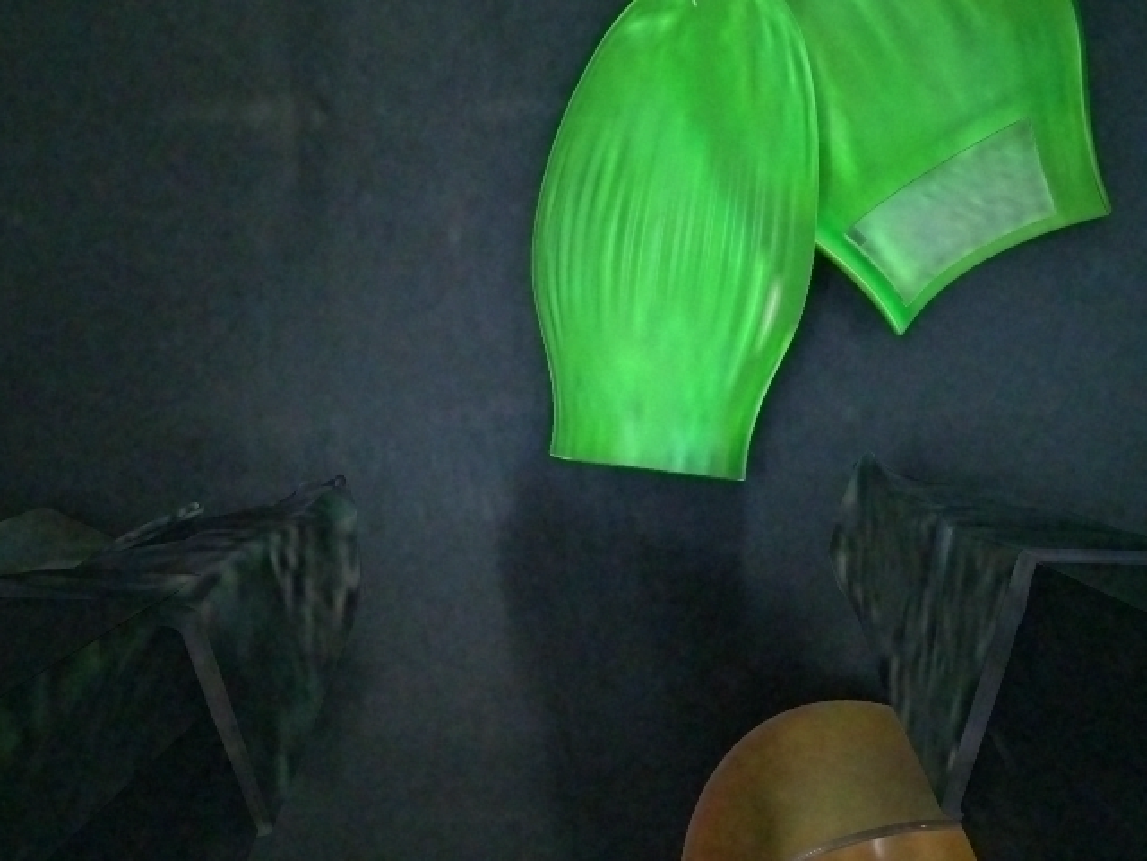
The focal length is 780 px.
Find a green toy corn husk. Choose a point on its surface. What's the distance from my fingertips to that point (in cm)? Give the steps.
Where the fingertips would meet: pixel (598, 509), depth ≈ 8.1 cm
Green toy corn husk: pixel (717, 300), depth ≈ 8.9 cm
Ahead = object depth - fingertip depth = 8.9 - 8.1 = 0.8 cm
Right of the fingertips ≈ 1.4 cm
Down from the fingertips ≈ -2.3 cm
Straight-line distance = sqrt(ahead^2 + right^2 + down^2) = sqrt(0.8^2 + 1.4^2 + (-2.3)^2) = 2.8 cm
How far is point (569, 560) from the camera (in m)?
0.11
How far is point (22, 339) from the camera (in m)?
0.11
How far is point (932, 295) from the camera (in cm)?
9.5
